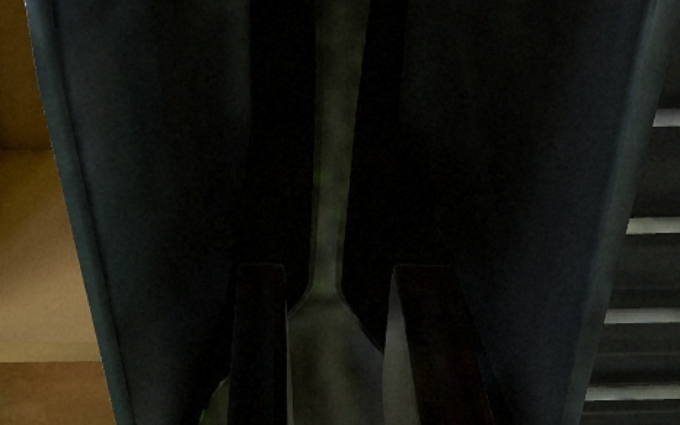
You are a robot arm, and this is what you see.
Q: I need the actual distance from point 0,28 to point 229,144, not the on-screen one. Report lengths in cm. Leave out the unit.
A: 38.5
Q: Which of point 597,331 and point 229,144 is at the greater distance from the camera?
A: point 229,144
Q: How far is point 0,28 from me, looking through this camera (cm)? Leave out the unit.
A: 46.6
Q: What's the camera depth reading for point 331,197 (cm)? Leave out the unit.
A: 12.1
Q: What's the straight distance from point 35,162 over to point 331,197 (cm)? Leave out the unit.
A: 42.0
